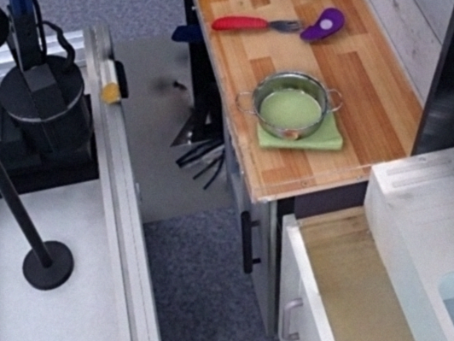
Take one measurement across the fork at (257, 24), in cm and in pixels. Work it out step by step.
Actual size ≈ 13.1 cm
Edges: (212, 22), (304, 27)
Apparent size = sqrt((304 - 212)^2 + (27 - 22)^2) = 92 px
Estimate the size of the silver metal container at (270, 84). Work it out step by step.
Actual size ≈ 9.5 cm
Edges: (262, 79), (319, 126)
Apparent size = sqrt((319 - 262)^2 + (126 - 79)^2) = 74 px
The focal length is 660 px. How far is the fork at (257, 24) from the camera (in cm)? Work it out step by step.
Distance from the camera = focal length * actual size / apparent size = 660 * 13.1 / 92 = 94.0 cm
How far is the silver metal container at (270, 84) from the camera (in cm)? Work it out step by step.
Distance from the camera = focal length * actual size / apparent size = 660 * 9.5 / 74 = 84.7 cm
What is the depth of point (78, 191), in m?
0.839
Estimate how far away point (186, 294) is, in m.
1.238
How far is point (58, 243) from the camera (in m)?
0.780
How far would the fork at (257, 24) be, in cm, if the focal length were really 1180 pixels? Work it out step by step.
Distance from the camera = focal length * actual size / apparent size = 1180 * 13.1 / 92 = 168.0 cm
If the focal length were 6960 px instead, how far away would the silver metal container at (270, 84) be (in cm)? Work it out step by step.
Distance from the camera = focal length * actual size / apparent size = 6960 * 9.5 / 74 = 893.5 cm
